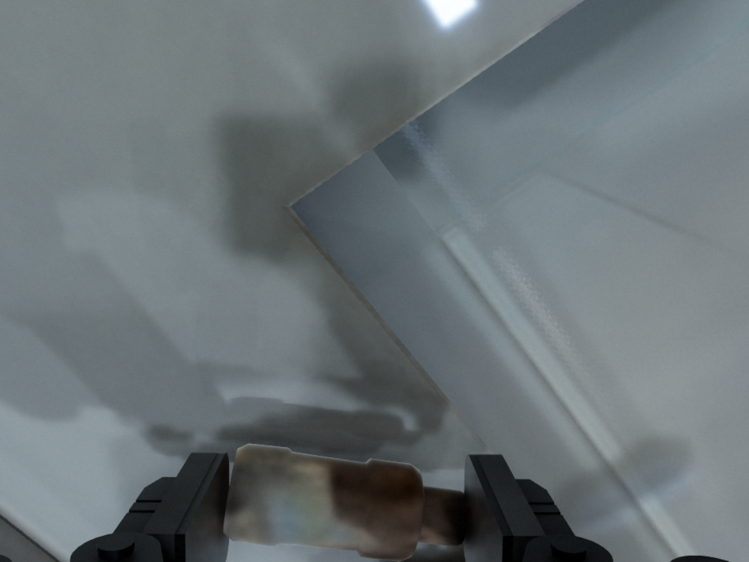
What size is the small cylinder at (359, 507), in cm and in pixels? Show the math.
True size ≈ 4.7 cm
Endpoints: (229, 490), (466, 521)
Apparent size = sqrt((466 - 229)^2 + (521 - 490)^2) = 239 px
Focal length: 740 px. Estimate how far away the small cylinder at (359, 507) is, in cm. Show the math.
Depth = focal length * true size / apparent size = 740 * 4.7 / 239 = 14.6 cm
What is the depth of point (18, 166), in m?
0.136
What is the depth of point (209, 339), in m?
0.153
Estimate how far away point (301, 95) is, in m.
0.132
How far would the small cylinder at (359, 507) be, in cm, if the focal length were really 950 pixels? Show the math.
Depth = focal length * true size / apparent size = 950 * 4.7 / 239 = 18.7 cm
